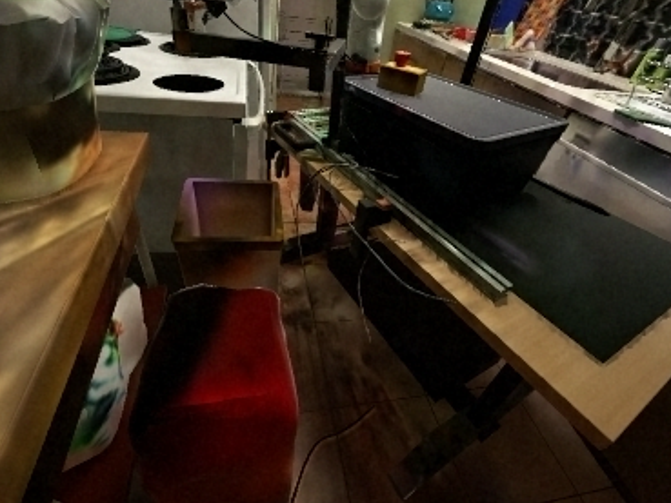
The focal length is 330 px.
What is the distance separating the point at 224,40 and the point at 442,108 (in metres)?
0.533

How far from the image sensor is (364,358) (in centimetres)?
130.1

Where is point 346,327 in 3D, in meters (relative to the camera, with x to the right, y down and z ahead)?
(0.039, 0.313, 1.396)

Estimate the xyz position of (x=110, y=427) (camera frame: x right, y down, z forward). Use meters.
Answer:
(-0.365, 0.282, 0.531)

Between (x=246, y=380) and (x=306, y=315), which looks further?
(x=306, y=315)

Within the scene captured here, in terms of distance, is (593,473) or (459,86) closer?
(459,86)

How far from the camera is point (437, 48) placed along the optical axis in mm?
1892

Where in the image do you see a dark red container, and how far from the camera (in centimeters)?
[190, 402], 33.5 centimeters

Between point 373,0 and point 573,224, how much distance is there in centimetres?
78.9

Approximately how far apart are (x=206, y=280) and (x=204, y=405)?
34.4cm

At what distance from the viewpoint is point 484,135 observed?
2.248 feet

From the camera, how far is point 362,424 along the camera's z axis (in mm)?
1118

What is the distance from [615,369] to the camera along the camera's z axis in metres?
0.535

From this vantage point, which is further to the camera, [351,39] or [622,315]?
[351,39]

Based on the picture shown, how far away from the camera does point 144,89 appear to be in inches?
29.96

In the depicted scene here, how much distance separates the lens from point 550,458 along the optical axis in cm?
113.2

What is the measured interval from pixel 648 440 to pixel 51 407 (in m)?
1.364

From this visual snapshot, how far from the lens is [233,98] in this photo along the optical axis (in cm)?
77.6
